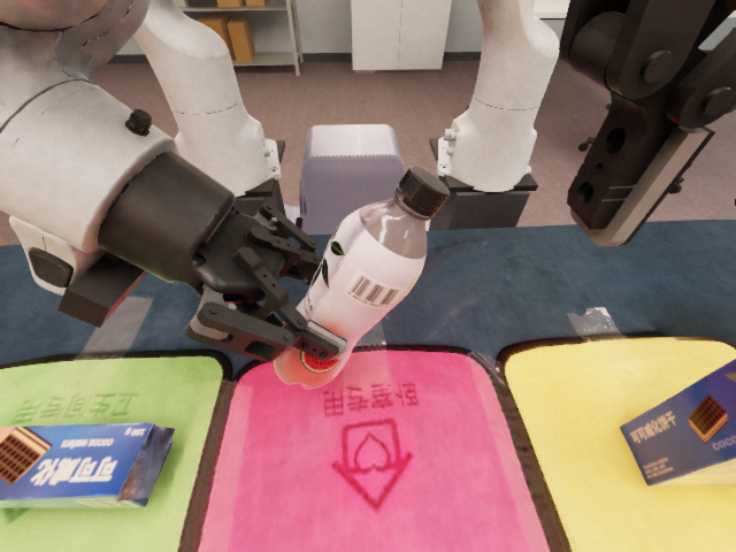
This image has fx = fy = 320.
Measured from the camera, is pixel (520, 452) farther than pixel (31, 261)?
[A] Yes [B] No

A

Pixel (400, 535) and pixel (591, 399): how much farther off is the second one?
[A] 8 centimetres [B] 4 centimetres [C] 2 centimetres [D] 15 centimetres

A

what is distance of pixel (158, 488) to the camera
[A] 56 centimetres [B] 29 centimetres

B

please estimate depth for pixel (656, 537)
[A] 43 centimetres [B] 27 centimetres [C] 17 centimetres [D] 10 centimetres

B

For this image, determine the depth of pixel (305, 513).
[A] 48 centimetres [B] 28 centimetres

B

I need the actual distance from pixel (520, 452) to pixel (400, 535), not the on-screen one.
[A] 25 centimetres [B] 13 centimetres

B

